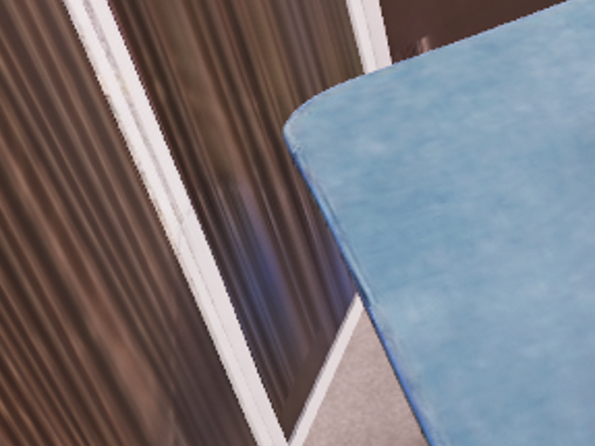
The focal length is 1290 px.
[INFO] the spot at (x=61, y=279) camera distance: 1.23 meters.
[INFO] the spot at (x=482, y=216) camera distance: 1.14 meters.
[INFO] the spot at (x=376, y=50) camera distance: 2.02 meters.
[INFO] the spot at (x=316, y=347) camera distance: 1.93 meters.
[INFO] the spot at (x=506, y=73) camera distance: 1.28 meters.
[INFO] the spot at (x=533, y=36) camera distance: 1.32 meters.
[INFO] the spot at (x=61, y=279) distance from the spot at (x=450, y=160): 0.38 meters.
